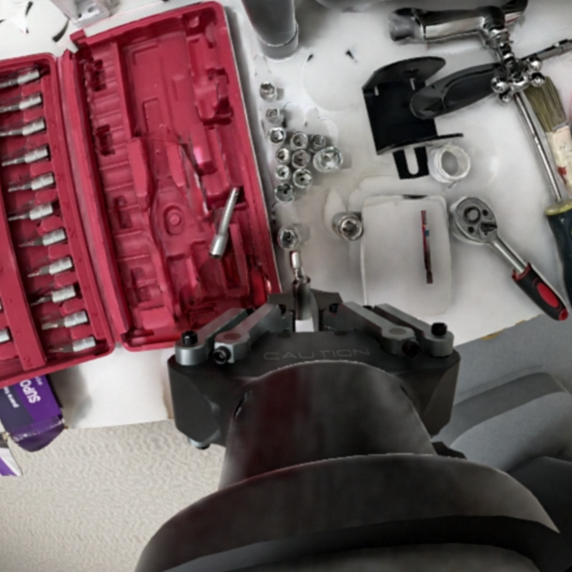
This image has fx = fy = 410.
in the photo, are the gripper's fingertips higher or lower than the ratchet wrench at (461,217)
Lower.

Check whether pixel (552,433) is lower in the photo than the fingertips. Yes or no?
Yes.

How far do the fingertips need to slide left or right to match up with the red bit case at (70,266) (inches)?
6 inches to the left.

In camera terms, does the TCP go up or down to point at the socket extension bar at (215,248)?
Up.

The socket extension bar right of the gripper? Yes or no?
No.

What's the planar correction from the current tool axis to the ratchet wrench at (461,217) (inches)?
4 inches to the right / 2 inches up.

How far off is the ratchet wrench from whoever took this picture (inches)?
10 inches.

